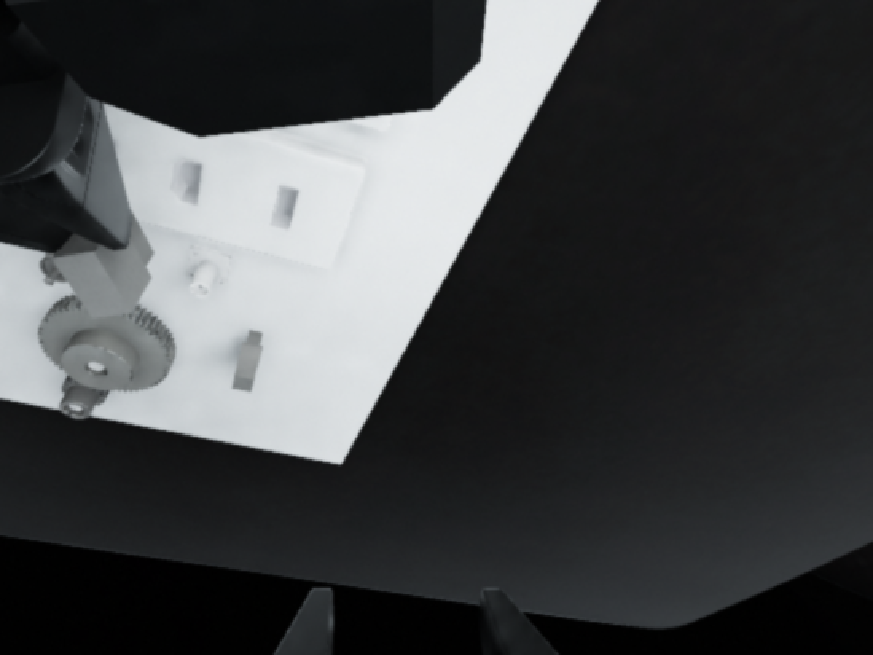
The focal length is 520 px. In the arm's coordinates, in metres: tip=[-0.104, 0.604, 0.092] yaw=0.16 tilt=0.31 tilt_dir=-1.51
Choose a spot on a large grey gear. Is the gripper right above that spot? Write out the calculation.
Large grey gear: pixel (69, 340)
Spot straight below the gripper: (394, 216)
Error right in the picture ~ -0.154 m
Error up in the picture ~ -0.067 m
Picture right, in the arm's axes = (cos(yaw), sin(yaw)) = (cos(0.16), sin(0.16)) = (0.987, 0.159)
Picture up, in the arm's axes = (-sin(yaw), cos(yaw)) = (-0.159, 0.987)
Move = error right * picture right + error up * picture up = -0.154 * (0.987, 0.159) + (-0.067) * (-0.159, 0.987) = (-0.141, -0.091) m
Goal = tip + move = (-0.104, 0.604) + (-0.141, -0.091) = (-0.245, 0.513) m
Length of the move = sqrt((-0.141)**2 + (-0.091)**2) = 0.168 m
Lined up (within 0.02 m)? 0.168 >= 0.02, so no
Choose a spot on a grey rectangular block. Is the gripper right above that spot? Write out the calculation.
Grey rectangular block: pixel (107, 295)
Spot straight below the gripper: (394, 216)
Error right in the picture ~ -0.079 m
Error up in the picture ~ 0.023 m, after correcting for the viewing angle (in raw pixels, the point is below the landing spot)
Picture right, in the arm's axes = (cos(yaw), sin(yaw)) = (cos(0.16), sin(0.16)) = (0.987, 0.159)
Picture up, in the arm's axes = (-sin(yaw), cos(yaw)) = (-0.159, 0.987)
Move = error right * picture right + error up * picture up = -0.079 * (0.987, 0.159) + 0.023 * (-0.159, 0.987) = (-0.082, 0.010) m
Goal = tip + move = (-0.104, 0.604) + (-0.082, 0.010) = (-0.186, 0.614) m
Length of the move = sqrt((-0.082)**2 + 0.010**2) = 0.083 m
Lined up (within 0.02 m)? 0.083 >= 0.02, so no
